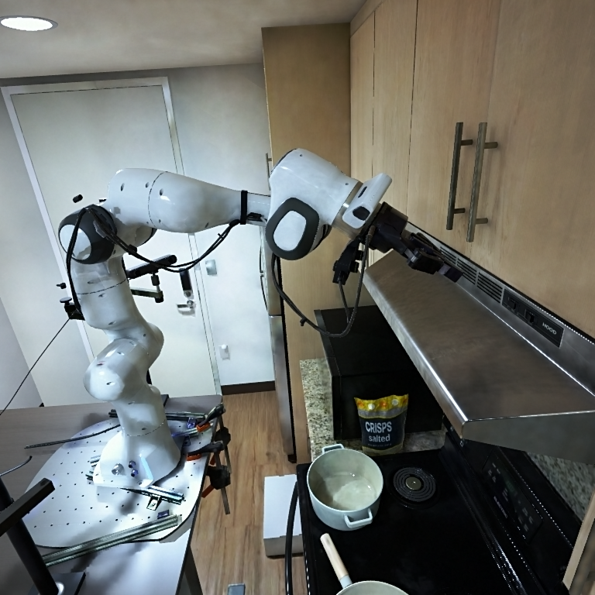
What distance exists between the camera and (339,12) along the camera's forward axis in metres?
1.451

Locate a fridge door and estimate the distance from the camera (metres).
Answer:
(273, 318), 2.172 metres

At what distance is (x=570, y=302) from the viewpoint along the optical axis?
0.514m

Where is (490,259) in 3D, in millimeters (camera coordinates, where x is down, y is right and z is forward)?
(-69, 350, 700)

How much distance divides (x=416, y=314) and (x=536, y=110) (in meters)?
0.405

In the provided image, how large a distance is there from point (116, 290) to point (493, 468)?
1.135 m

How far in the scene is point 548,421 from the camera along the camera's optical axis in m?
0.491

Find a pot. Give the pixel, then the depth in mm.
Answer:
[349, 505], 1279 mm

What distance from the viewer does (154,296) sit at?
128.9cm

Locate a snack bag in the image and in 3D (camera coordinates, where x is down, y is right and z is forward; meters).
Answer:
(376,437), at (0.541, 0.304, 1.494)

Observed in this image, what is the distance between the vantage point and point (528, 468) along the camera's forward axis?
105.5 centimetres

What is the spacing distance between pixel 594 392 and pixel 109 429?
3.982ft

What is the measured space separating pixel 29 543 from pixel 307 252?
747mm

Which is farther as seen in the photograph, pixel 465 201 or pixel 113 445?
pixel 113 445

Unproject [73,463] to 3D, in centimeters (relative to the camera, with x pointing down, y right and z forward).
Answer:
(48.1, -64.9, 111.8)

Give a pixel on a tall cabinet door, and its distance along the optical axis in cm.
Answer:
(360, 46), 147.0 cm

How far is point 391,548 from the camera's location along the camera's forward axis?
3.803 ft

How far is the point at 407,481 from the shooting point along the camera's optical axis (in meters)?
1.356

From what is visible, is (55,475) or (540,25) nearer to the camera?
(540,25)

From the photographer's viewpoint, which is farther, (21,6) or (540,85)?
(21,6)

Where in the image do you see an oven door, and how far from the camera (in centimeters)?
[291,518], 133.7 centimeters

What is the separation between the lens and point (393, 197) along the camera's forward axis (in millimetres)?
1227
